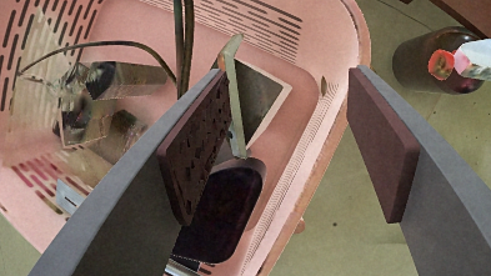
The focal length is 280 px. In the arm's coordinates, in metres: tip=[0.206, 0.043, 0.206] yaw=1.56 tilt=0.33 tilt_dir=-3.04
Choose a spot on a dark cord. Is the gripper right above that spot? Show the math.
Dark cord: pixel (183, 46)
Where the gripper would land: (300, 89)
Error right in the image ~ -0.067 m
Error up in the image ~ 0.030 m
Image right, in the arm's axes = (cos(yaw), sin(yaw)) = (cos(1.56), sin(1.56)) = (0.011, 1.000)
Image up, in the arm's axes = (-sin(yaw), cos(yaw)) = (-1.000, 0.011)
Move = error right * image right + error up * image up = -0.067 * (0.011, 1.000) + 0.030 * (-1.000, 0.011) = (-0.031, -0.067) m
Target = tip + move = (0.206, 0.043) + (-0.031, -0.067) = (0.175, -0.024) m
Distance to move = sqrt((-0.031)**2 + (-0.067)**2) = 0.074 m
Lined up (within 0.02 m)? 0.074 >= 0.02, so no
